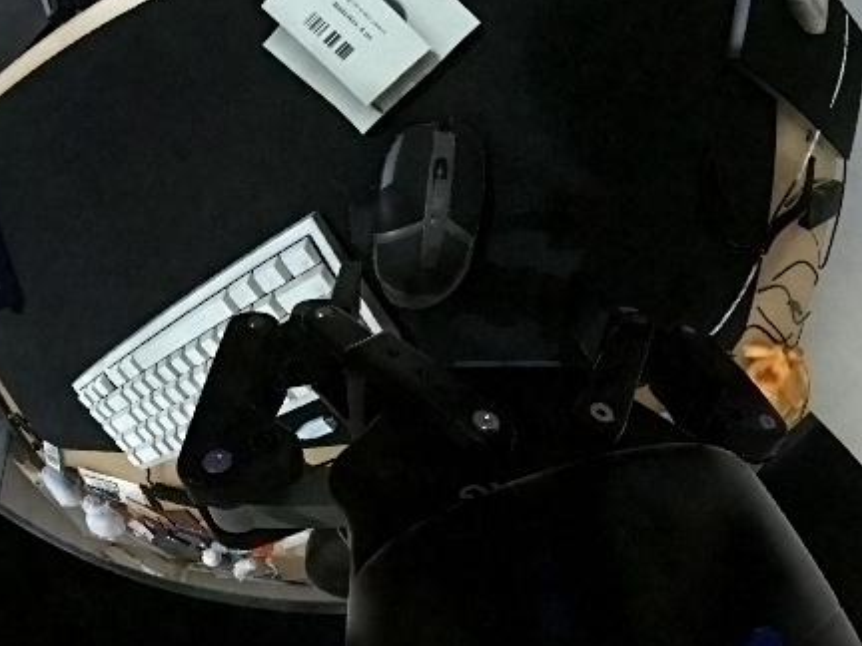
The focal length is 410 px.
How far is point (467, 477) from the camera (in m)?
0.067
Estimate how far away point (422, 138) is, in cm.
22.7
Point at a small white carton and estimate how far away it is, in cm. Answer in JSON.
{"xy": [374, 64], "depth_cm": 19.9}
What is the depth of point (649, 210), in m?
0.273
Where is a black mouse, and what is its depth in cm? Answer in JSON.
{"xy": [416, 188], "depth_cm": 22.4}
